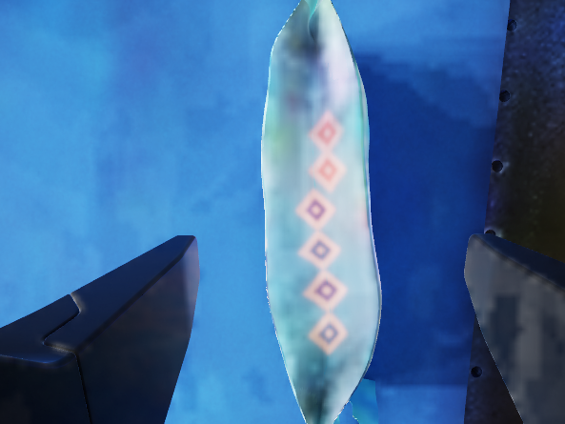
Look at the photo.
Camera distance of the point at column 111, row 341?
A) 4.1 centimetres B) 6.8 centimetres
Answer: B)
Camera-to-blue packet at column 331, row 228 range?
A) 51.1 centimetres B) 8.5 centimetres C) 28.1 centimetres D) 15.5 centimetres
Answer: D)
Could you check if the point at column 204, row 359 is closer to the camera than 10 centimetres?
A) No B) Yes
Answer: A)
How far into the scene is the point at column 508, row 153, counting from the camera?
A) 22.4 centimetres B) 38.5 centimetres
Answer: A)
Which of the two, the point at column 474, row 193 or the point at column 272, row 175, is further from the camera?
A) the point at column 272, row 175 B) the point at column 474, row 193
Answer: B)
Measure how far the blue packet at column 331, row 228 and the point at column 508, row 153 are from each other.
A) 5.3 centimetres B) 11.2 centimetres
Answer: B)
How far from the camera would you say the point at column 400, row 121 is?
A) 11.3 centimetres B) 22.2 centimetres
Answer: B)
